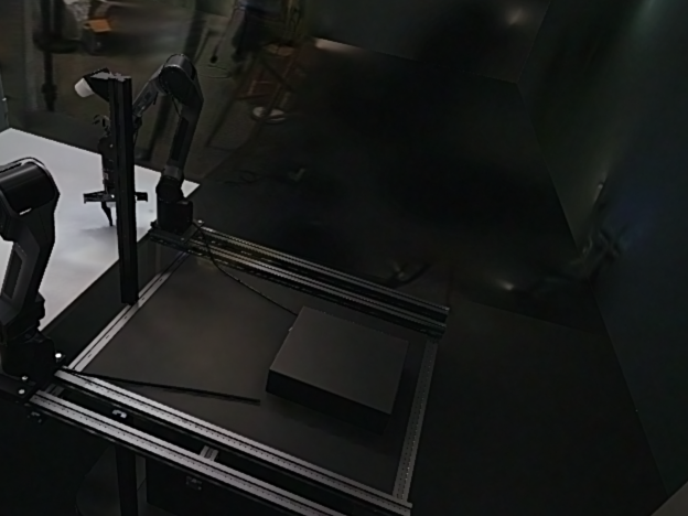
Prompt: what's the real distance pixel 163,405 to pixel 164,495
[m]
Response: 0.439 m

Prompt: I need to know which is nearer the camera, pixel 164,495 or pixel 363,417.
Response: pixel 363,417

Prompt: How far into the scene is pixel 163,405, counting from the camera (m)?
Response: 1.007 m

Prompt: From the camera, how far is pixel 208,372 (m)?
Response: 1.131 m

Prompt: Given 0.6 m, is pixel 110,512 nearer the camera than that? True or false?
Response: false

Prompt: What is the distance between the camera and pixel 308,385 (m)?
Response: 1.079 m

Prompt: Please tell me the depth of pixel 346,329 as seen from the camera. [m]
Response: 1.239 m

